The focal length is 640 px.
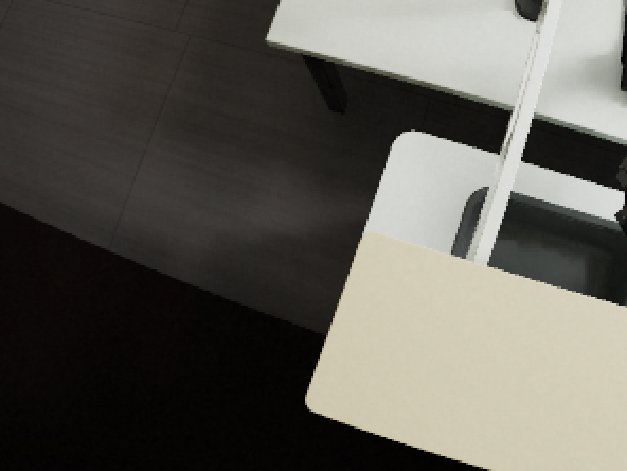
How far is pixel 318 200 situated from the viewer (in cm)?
139.5

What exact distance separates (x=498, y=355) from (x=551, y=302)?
46 mm

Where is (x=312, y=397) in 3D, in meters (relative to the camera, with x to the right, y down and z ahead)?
(0.000, 0.104, 0.404)

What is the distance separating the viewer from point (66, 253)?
1481 mm

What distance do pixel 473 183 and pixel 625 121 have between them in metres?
0.30

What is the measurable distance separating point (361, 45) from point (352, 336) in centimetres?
66.4

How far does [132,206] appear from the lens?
1.47 meters

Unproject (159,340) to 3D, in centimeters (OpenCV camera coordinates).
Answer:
(-34.2, 24.1, 141.6)

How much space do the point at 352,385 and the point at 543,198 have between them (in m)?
0.48

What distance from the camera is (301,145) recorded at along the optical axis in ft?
4.64

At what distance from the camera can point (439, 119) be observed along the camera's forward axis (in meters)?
1.37

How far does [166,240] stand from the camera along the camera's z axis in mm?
1446

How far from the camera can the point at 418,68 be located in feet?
3.09

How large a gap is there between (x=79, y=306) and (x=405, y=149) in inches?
38.33

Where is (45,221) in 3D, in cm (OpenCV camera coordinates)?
(-66.3, -2.1, 150.8)

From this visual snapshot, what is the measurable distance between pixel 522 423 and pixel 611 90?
2.247 ft

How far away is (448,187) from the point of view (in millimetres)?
800

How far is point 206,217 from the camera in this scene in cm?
143.5
